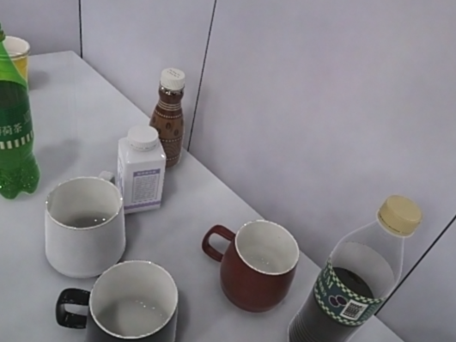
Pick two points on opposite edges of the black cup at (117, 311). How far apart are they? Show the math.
Physical size ≈ 12.0 cm
Opposite edges: (55, 311), (177, 311)
Size in the image = 177 - 55 = 122 px
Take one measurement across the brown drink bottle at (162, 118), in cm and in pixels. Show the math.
Physical size ≈ 5.1 cm
Opposite edges: (150, 118), (183, 118)
Size in the image = 183 - 150 = 33 px
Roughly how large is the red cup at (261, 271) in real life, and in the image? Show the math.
Physical size ≈ 10.4 cm
Opposite edges: (240, 226), (278, 305)
Size in the image = sqrt((278 - 240)^2 + (305 - 226)^2) = 88 px
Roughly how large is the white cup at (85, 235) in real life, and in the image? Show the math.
Physical size ≈ 12.0 cm
Opposite edges: (85, 176), (85, 277)
Size in the image = 277 - 176 = 101 px
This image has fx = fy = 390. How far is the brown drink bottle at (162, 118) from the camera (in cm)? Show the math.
Depth = focal length * physical size / size in the image = 390 * 5.1 / 33 = 60.3 cm
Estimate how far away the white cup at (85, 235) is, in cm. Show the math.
Depth = focal length * physical size / size in the image = 390 * 12.0 / 101 = 46.3 cm
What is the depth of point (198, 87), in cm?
63.4
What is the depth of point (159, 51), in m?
0.672
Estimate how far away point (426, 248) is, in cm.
44.7
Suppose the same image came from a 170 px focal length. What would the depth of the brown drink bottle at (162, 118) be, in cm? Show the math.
Depth = focal length * physical size / size in the image = 170 * 5.1 / 33 = 26.3 cm
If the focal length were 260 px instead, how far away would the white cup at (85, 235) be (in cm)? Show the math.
Depth = focal length * physical size / size in the image = 260 * 12.0 / 101 = 30.9 cm
